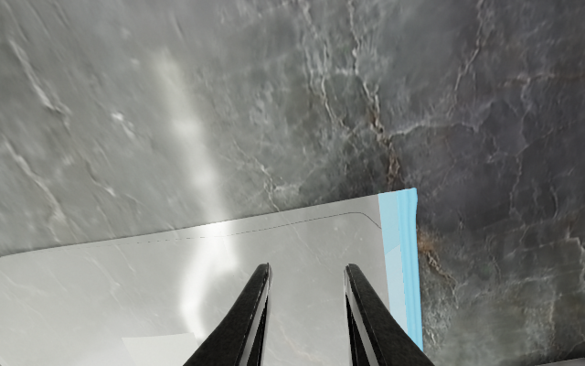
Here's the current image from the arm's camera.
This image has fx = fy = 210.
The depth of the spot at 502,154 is 10cm.
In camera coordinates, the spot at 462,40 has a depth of 9cm.
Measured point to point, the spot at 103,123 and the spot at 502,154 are 20cm apart.
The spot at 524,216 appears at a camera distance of 11cm.
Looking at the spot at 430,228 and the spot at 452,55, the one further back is the spot at 430,228.
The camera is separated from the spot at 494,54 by 9cm.
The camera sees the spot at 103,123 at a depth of 11cm.
